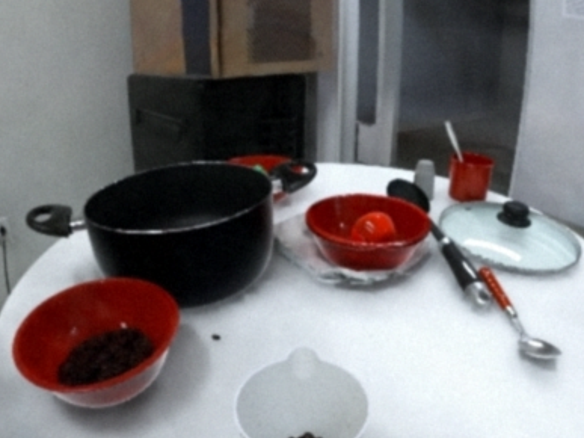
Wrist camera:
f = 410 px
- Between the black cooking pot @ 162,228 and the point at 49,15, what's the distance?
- About 109.3 cm, straight-line.
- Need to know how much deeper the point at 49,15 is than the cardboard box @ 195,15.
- The gap is 26.2 cm.
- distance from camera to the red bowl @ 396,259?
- The camera is 47.8 cm from the red bowl @ 396,259.
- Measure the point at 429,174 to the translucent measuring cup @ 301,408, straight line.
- Approximately 55.3 cm.
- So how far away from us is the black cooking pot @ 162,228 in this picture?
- Roughly 62.2 cm.
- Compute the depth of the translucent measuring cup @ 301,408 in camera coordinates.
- 28.1 cm or so.
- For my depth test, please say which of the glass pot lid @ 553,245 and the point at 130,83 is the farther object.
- The more distant is the point at 130,83.
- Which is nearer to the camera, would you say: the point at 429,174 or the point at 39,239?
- It's the point at 429,174.
